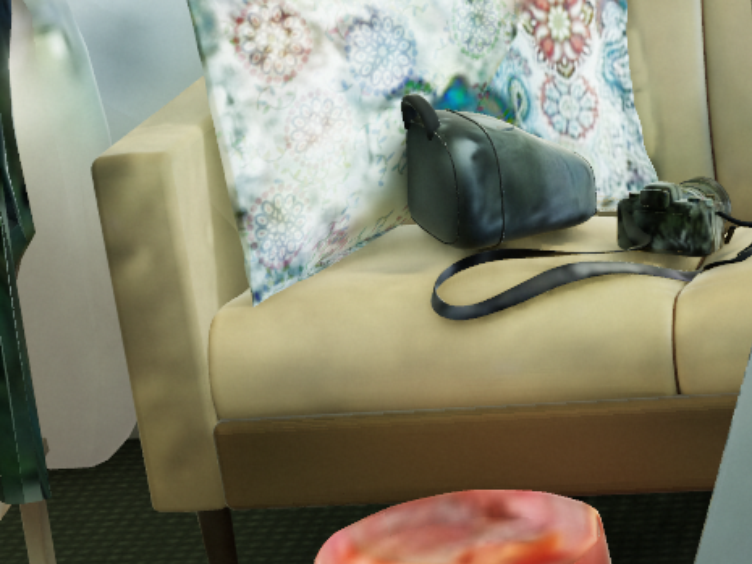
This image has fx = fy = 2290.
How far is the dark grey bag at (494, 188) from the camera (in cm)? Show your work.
True span ≈ 24.9 cm
Opposite edges: (407, 162), (590, 218)
Span in the image = √((590 − 407)² + (218 − 162)²) = 191 px
Distance from the camera = focal length × true span ÷ span in the image = 2290 × 24.9 ÷ 191 = 298.5 cm
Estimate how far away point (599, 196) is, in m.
3.158
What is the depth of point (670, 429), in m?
2.762
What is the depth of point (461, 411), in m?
2.828
